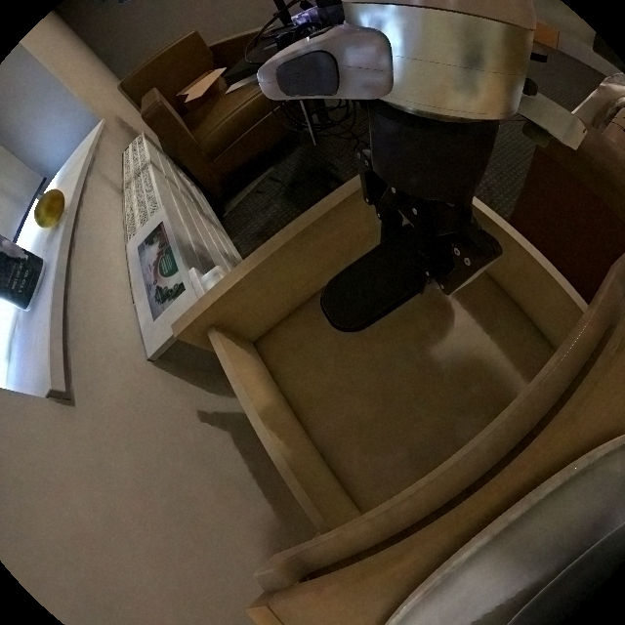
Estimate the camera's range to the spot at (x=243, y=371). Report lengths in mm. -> 284 mm.
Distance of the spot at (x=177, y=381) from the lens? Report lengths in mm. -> Roughly 397 mm from the viewpoint.
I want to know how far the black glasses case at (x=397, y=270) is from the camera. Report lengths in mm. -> Its depth is about 237 mm.
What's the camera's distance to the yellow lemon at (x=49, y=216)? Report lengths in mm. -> The camera is 296 mm from the yellow lemon at (x=49, y=216).
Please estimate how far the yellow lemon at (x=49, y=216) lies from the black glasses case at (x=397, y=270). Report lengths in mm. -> 547 mm or so.
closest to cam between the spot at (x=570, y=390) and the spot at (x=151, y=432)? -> Should be the spot at (x=570, y=390).
